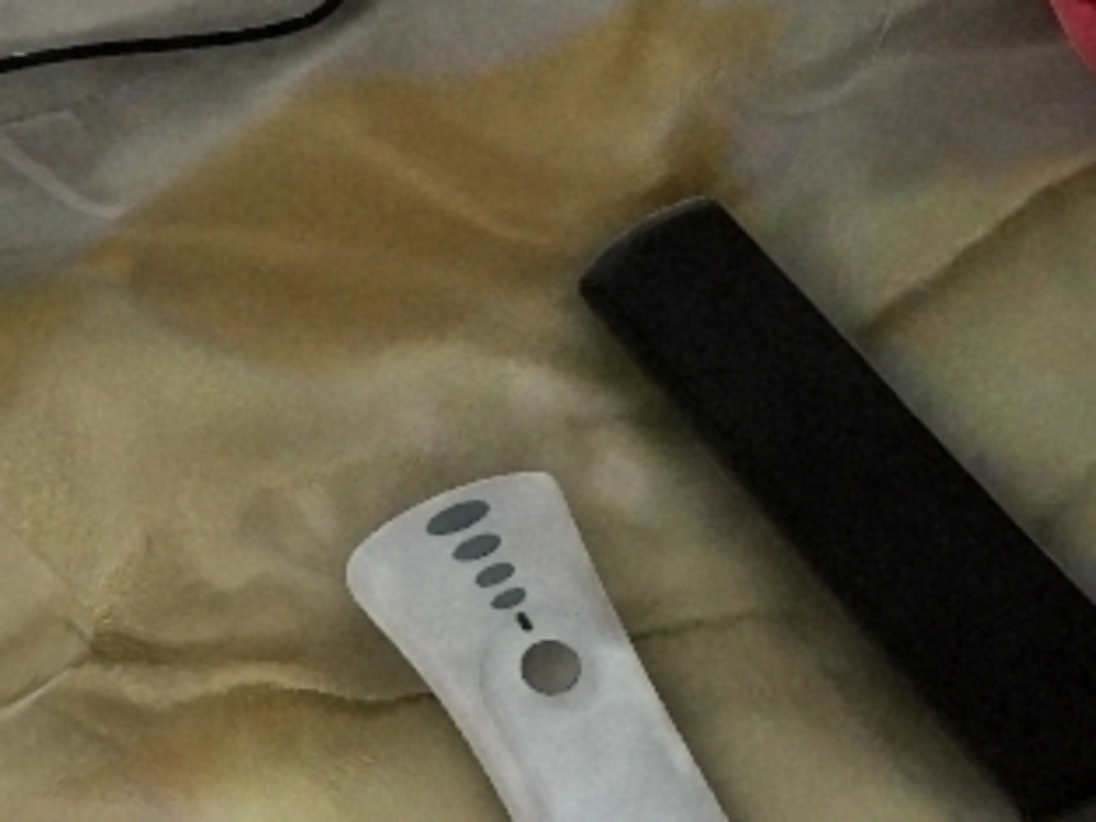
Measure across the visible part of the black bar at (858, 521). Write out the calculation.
Actual size ≈ 4.8 cm
Edges: (805, 567), (944, 448)
Apparent size = √((944 − 805)² + (567 − 448)²) = 183 px
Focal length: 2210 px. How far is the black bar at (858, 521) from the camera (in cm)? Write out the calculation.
Depth = focal length × actual size ÷ apparent size = 2210 × 4.8 ÷ 183 = 58.0 cm
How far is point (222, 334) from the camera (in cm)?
64.6
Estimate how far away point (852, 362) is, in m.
0.603
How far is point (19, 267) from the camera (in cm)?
68.6
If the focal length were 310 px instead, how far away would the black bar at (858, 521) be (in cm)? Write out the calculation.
Depth = focal length × actual size ÷ apparent size = 310 × 4.8 ÷ 183 = 8.1 cm
